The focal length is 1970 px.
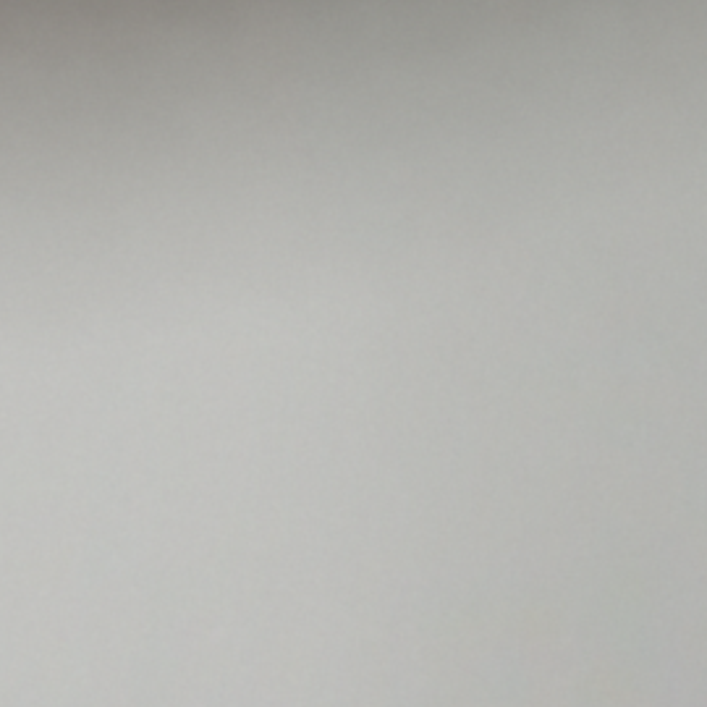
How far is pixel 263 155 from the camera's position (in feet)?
0.922

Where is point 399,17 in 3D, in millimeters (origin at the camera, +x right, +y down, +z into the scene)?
(7, -48, 287)

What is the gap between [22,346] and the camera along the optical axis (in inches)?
10.78

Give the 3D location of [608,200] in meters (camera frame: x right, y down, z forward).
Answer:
(0.036, -0.021, 0.277)

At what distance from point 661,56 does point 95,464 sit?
0.099m

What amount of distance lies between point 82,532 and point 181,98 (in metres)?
0.064

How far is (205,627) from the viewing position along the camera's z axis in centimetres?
26.1

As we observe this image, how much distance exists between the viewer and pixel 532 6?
286mm

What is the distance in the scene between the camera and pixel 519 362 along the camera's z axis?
0.271 metres

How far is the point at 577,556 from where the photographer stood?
0.262m

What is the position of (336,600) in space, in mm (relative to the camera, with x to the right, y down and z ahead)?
(-2, 33, 262)

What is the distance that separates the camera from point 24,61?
0.940 feet

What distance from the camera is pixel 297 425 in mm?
269

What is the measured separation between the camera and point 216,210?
10.97 inches
